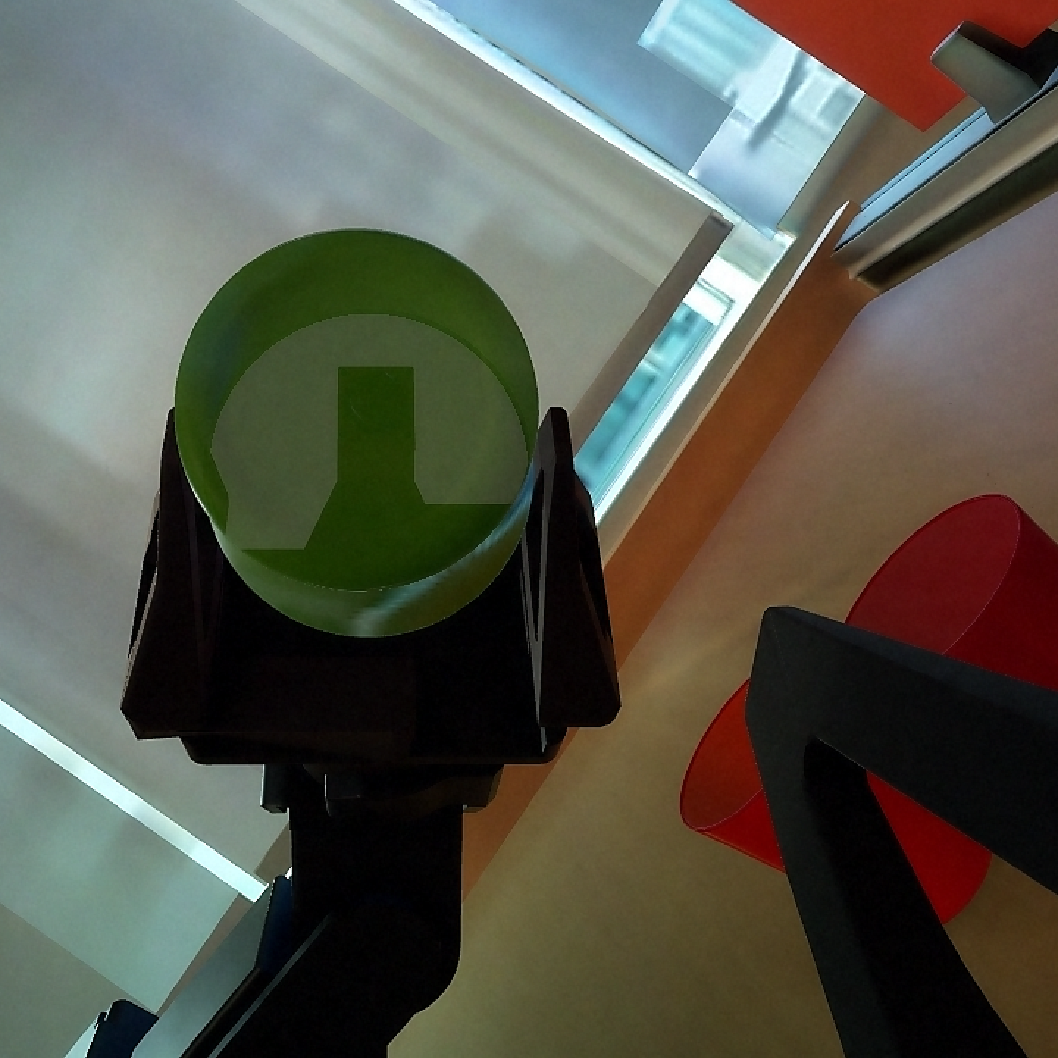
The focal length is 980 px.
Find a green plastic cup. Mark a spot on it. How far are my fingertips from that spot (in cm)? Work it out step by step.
Where the fingertips would meet: pixel (360, 659), depth ≈ 10.3 cm
Green plastic cup: pixel (368, 403), depth ≈ 14.6 cm
Forward = object depth - fingertip depth = 14.6 - 10.3 = 4.3 cm
Right of the fingertips ≈ -0.1 cm
Down from the fingertips ≈ -3.3 cm
Straight-line distance = √(forward² + right² + down²) = √(4.3² + (-0.1)² + (-3.3)²) = 5.4 cm
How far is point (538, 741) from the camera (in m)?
0.261
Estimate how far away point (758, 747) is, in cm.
10.1
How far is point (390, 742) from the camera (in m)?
0.246
